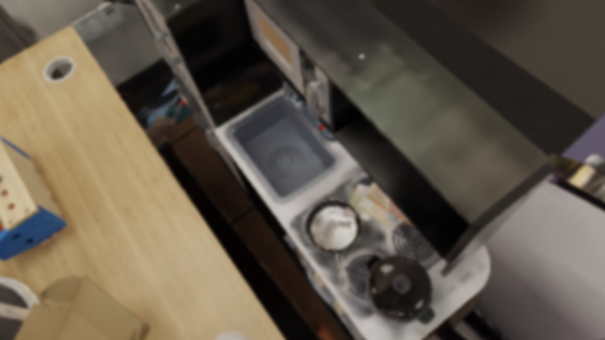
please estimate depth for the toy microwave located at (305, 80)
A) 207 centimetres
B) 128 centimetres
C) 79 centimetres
C) 79 centimetres
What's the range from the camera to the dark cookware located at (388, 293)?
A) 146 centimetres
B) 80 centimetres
B) 80 centimetres
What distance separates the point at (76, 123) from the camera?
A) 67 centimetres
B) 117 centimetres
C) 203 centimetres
B) 117 centimetres
